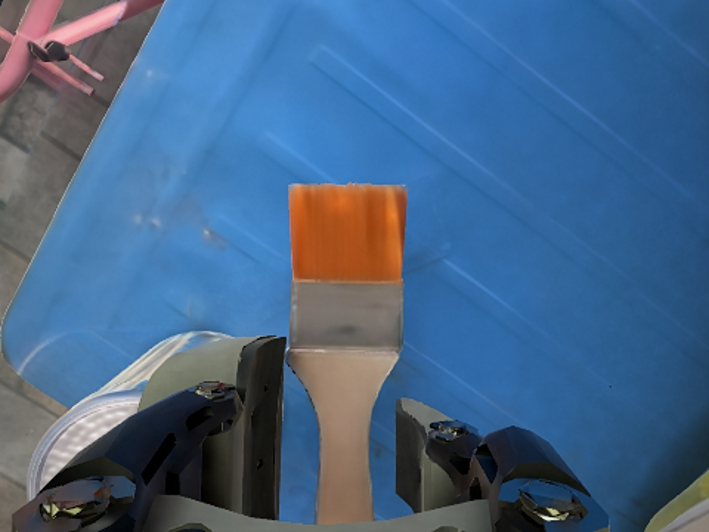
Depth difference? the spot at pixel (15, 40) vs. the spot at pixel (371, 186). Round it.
10 inches
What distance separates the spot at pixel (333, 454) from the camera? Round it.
4 inches
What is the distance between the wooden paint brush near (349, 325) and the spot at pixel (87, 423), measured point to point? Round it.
4 inches
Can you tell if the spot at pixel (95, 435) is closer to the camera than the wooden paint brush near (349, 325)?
No
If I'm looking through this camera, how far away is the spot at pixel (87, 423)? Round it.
5 inches
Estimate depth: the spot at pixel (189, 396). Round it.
2 inches
